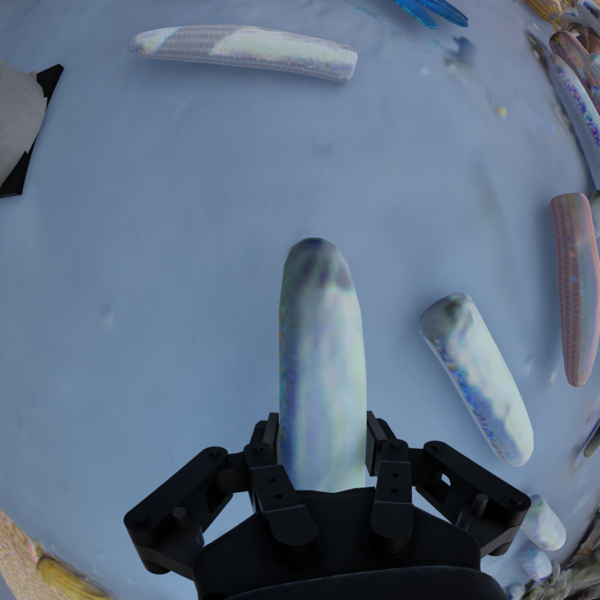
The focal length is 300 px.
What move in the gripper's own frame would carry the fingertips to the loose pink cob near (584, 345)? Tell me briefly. Estimate: 9.2 in to the right, 1.3 in up and 0.6 in forward.
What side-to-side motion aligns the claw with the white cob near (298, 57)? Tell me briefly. About 0.5 in to the left.
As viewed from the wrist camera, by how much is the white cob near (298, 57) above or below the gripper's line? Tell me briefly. Estimate: 10.1 in up.
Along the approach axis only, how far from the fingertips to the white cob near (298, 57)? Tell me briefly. Approx. 1.3 in.
